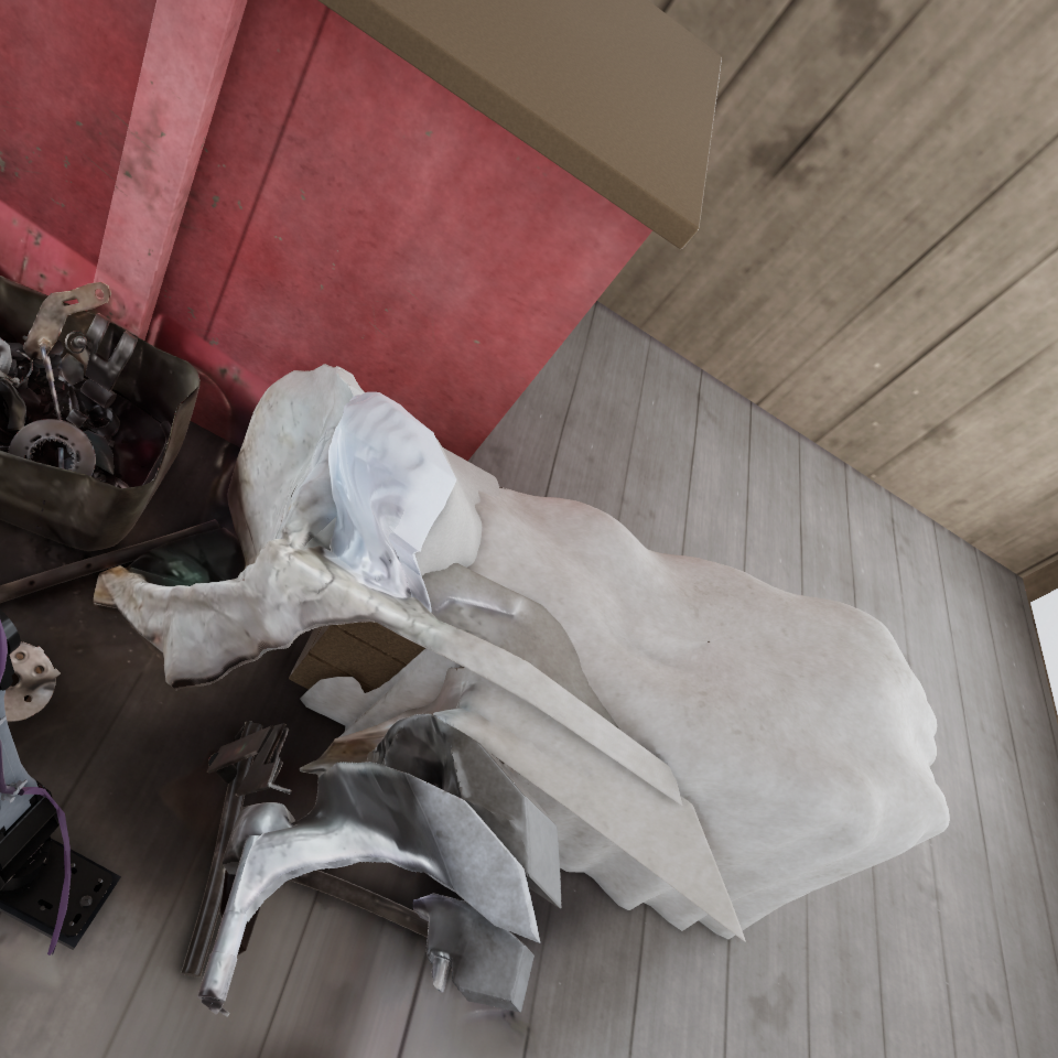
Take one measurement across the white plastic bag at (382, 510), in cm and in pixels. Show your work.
Real size: about 18.6 cm
Edges: (370, 578), (403, 407)
Size in pixels = sqrt((403 - 370)^2 + (578 - 407)^2) = 174 px
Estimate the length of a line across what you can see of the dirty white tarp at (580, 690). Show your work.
Real size: about 98.0 cm
Edges: (234, 529), (914, 846)
Size in pixels = sqrt((914 - 234)^2 + (846 - 529)^2) = 750 px
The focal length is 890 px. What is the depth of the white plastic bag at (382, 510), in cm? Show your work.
Distance from the camera = focal length * real size / size in pixels = 890 * 18.6 / 174 = 95.1 cm
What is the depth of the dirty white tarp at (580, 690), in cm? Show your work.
Distance from the camera = focal length * real size / size in pixels = 890 * 98.0 / 750 = 116.3 cm
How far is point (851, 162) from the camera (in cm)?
181.6
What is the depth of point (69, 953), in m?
0.949
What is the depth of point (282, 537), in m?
0.912
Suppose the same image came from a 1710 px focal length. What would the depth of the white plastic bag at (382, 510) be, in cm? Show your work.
Distance from the camera = focal length * real size / size in pixels = 1710 * 18.6 / 174 = 182.8 cm
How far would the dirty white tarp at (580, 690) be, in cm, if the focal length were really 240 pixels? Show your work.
Distance from the camera = focal length * real size / size in pixels = 240 * 98.0 / 750 = 31.4 cm
